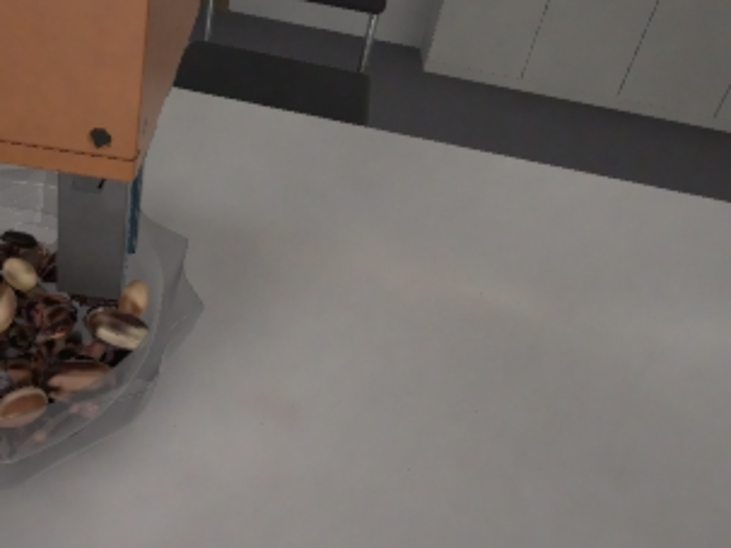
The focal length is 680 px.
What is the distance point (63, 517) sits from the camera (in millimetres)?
241

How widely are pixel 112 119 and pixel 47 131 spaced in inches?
0.61

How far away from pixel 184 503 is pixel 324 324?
5.01 inches

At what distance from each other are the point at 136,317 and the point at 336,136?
0.32 meters

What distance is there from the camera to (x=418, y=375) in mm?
349

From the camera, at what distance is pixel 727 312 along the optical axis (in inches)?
18.53

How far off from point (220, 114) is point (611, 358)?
342 mm

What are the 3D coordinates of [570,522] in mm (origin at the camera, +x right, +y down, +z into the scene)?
(77, 96, 303)

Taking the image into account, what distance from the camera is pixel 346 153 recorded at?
0.54 metres

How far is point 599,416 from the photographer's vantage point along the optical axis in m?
0.36

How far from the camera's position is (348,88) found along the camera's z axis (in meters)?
1.48

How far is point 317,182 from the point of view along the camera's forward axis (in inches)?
19.20

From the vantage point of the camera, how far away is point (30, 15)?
0.12 m

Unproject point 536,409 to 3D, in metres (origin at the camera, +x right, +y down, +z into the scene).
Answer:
(0.077, 0.061, 0.352)

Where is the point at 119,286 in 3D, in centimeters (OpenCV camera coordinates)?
(-9.2, 0.3, 24.0)

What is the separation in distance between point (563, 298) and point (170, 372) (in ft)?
0.81

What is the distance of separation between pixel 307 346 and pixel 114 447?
0.11 meters

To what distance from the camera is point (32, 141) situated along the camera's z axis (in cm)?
14.2
